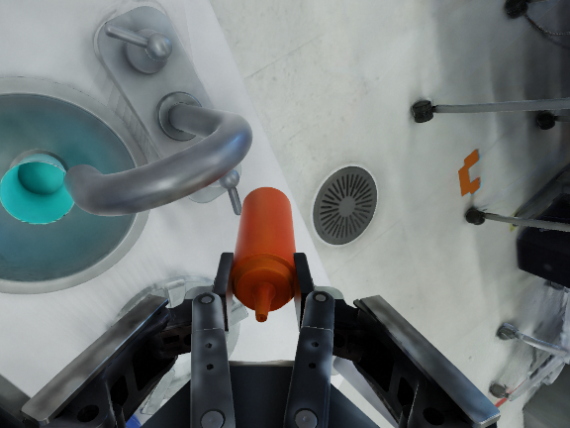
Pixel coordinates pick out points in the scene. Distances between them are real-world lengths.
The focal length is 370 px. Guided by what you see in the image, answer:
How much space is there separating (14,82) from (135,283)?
0.182m

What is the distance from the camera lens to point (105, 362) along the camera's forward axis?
0.386 feet

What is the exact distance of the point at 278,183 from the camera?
1.242 feet

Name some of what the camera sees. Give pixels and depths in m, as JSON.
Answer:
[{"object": "faucet handle", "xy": [147, 45], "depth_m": 0.223}, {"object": "orange bottle", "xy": [259, 235], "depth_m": 0.194}, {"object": "teal cup", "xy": [20, 196], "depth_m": 0.289}]

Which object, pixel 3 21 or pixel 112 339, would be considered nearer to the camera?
pixel 112 339

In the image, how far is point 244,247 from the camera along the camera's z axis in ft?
0.617

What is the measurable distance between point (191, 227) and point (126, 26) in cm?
17.1

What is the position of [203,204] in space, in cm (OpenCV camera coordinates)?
(-7.7, -0.9, 34.1)

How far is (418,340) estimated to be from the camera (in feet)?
0.433

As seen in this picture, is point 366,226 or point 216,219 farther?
point 366,226

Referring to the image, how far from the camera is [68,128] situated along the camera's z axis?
11.94 inches

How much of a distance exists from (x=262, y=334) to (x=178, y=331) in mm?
298

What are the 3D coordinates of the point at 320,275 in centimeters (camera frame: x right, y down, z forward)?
(4.1, 7.4, 44.8)

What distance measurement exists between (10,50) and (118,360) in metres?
0.232

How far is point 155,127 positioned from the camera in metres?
0.284

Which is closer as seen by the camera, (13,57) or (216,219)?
(13,57)

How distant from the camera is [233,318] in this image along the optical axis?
1.201ft

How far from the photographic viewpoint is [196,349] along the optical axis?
0.397 ft
